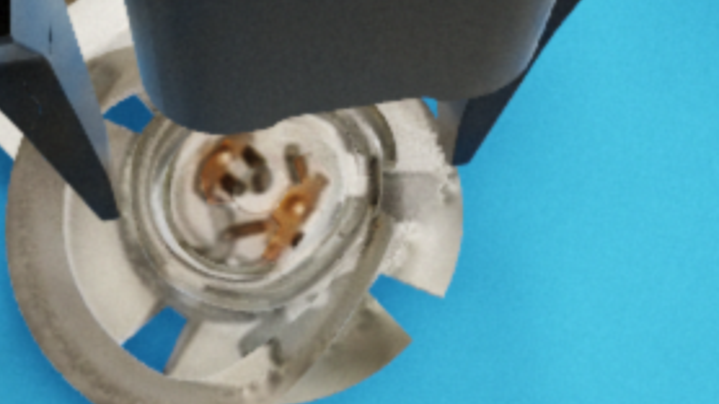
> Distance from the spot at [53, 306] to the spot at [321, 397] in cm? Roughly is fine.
7 centimeters or so.
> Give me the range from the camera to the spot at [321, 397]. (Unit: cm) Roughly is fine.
About 25 centimeters.
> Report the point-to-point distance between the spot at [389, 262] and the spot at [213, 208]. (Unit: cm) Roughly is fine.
Around 4 centimeters, point to point.
